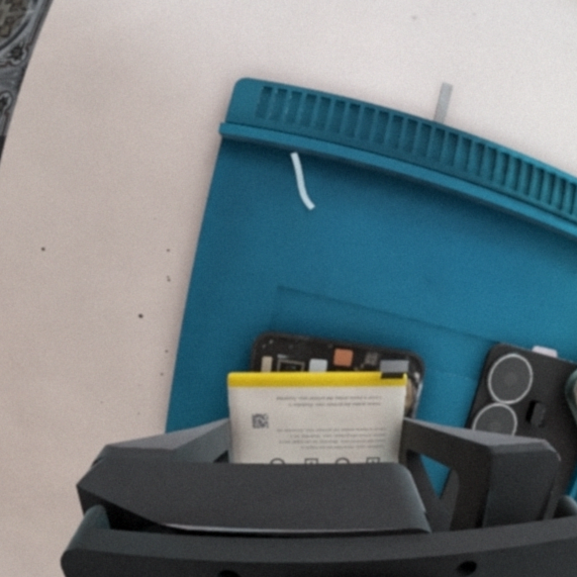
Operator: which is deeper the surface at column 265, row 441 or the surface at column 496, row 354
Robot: the surface at column 496, row 354
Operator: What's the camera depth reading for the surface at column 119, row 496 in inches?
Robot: Looks like 3.1 in.
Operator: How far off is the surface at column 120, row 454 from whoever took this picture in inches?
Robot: 3.5 in or so.
